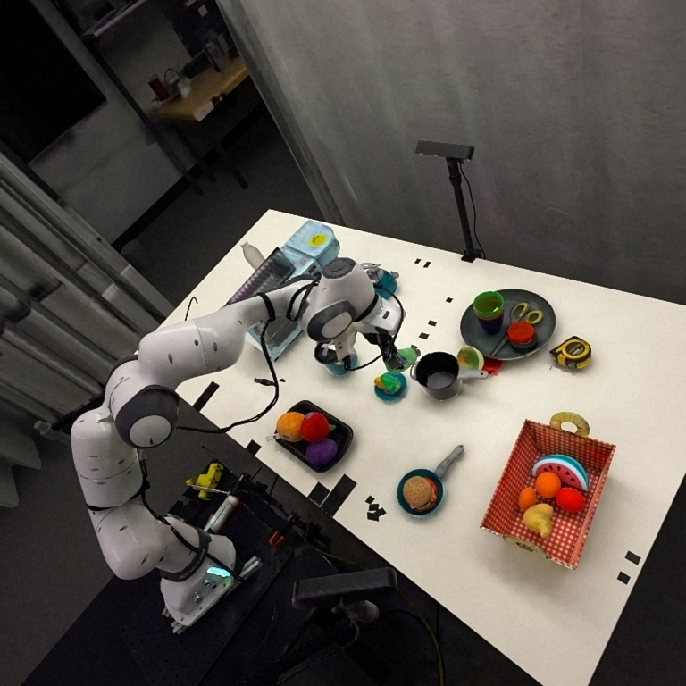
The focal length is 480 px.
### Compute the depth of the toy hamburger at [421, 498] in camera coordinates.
approximately 110cm

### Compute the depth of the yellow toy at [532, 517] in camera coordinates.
approximately 98cm

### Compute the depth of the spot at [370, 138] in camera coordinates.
approximately 212cm

